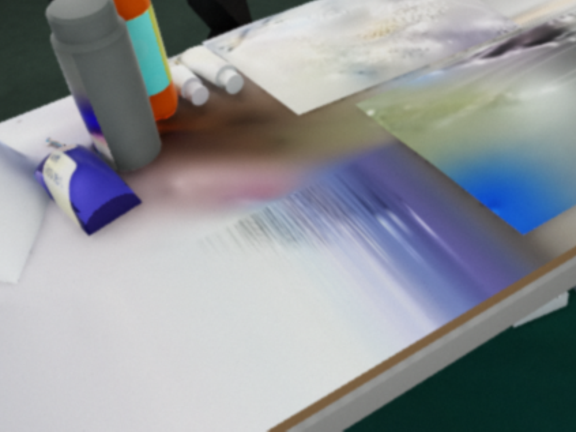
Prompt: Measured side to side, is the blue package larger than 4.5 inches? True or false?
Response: false

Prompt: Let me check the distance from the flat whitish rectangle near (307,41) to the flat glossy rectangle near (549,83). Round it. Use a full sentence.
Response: As the crow flies, the flat whitish rectangle near (307,41) to the flat glossy rectangle near (549,83) is 13 inches.

